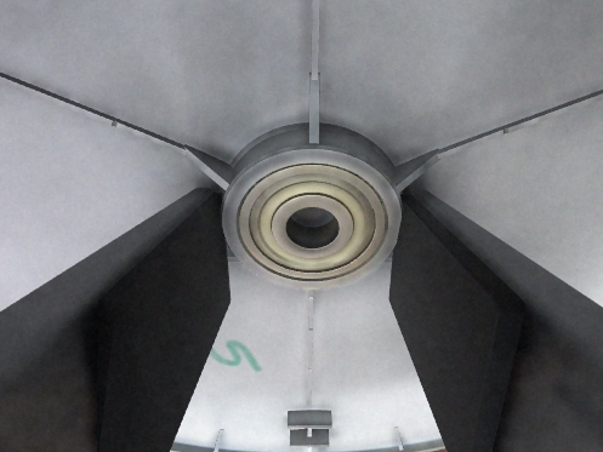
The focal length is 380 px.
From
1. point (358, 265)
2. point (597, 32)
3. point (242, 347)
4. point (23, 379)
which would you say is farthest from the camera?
point (242, 347)

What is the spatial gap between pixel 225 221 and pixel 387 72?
1.78 inches

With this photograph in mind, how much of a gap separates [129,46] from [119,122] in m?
0.01

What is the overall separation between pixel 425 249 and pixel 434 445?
10.2cm

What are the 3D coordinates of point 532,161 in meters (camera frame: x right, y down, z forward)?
(0.050, -0.014, 0.080)

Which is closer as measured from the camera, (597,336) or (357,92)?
(597,336)

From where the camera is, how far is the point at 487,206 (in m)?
0.09

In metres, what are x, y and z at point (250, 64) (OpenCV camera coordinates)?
(-0.009, -0.029, 0.072)

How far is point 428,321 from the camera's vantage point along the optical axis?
0.06 metres

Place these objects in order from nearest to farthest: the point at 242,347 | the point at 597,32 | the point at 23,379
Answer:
1. the point at 23,379
2. the point at 597,32
3. the point at 242,347

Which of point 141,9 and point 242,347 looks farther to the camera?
point 242,347

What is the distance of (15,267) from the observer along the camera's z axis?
97 mm

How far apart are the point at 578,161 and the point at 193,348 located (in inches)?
3.38

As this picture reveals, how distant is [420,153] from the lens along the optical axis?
83 mm

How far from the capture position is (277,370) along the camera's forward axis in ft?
0.42

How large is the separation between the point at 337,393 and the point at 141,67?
0.12m

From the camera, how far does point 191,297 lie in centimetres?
6.5

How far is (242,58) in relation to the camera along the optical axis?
71 millimetres

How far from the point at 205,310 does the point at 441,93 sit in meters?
0.06

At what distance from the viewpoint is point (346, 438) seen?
0.450 ft

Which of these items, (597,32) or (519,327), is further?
(597,32)

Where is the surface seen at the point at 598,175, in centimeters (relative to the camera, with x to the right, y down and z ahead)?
(6.4, -1.1, 7.9)

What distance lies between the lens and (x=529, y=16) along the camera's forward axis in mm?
62
